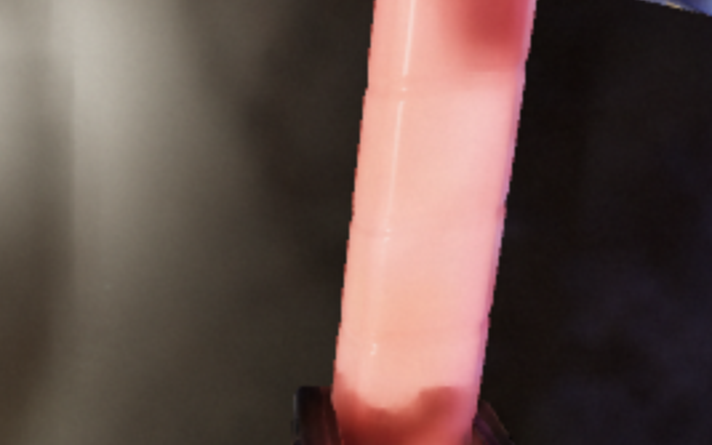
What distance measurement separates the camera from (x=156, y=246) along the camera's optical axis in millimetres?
285

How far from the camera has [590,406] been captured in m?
0.317

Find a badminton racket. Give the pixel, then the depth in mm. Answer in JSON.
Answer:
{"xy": [414, 254], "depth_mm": 141}

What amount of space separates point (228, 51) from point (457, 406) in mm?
163

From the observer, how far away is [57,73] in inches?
10.56

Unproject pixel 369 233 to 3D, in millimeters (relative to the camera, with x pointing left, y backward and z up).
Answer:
(-2, -142, -1)

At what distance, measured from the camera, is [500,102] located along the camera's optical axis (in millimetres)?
136

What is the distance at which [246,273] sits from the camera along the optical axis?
0.291m

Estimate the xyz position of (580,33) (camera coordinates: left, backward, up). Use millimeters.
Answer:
(-71, -288, 62)

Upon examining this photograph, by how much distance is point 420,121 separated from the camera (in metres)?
0.136

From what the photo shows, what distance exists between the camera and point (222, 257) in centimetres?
28.8

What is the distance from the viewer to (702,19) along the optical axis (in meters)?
0.292
